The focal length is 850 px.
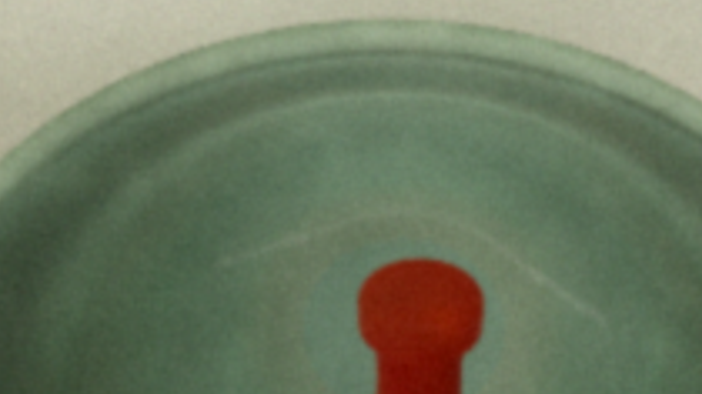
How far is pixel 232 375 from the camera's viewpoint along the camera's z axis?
0.680 feet

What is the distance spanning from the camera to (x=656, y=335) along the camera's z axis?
0.182m

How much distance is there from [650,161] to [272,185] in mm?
85

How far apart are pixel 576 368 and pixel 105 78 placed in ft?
0.428

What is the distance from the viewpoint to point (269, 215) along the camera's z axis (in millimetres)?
192

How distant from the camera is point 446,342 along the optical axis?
0.106 meters

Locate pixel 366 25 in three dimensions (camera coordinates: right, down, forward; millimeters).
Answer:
(2, -22, 108)

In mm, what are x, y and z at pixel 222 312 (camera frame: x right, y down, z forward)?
(-29, 27, 202)

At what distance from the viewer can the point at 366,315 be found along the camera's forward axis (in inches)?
4.30

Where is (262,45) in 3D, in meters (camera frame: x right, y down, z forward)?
(-0.011, -0.019, 0.109)

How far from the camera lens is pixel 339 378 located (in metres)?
0.211

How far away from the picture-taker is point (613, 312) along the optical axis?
0.190m

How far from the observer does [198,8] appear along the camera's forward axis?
0.643ft

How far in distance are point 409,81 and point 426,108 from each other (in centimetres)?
3.3

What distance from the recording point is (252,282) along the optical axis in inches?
7.91
